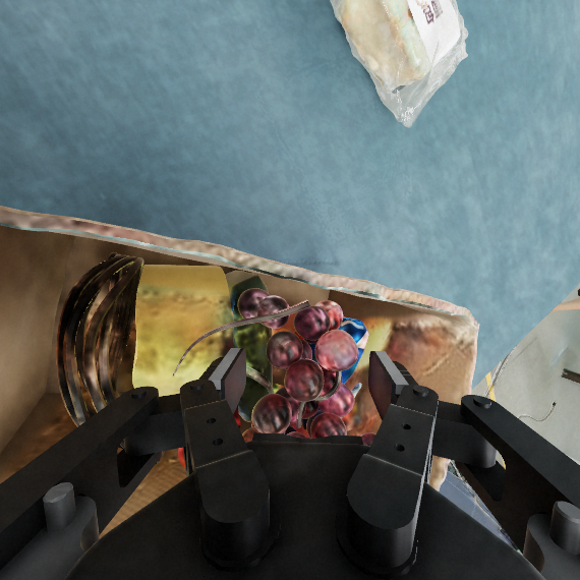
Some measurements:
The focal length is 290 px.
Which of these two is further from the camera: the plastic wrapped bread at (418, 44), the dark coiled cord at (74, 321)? plastic wrapped bread
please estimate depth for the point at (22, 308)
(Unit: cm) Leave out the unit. 14.4
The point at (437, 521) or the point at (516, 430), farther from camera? point at (516, 430)
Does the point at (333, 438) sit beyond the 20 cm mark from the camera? No.
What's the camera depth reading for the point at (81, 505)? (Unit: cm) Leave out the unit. 6.8
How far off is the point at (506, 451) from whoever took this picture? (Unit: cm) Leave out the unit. 7.6
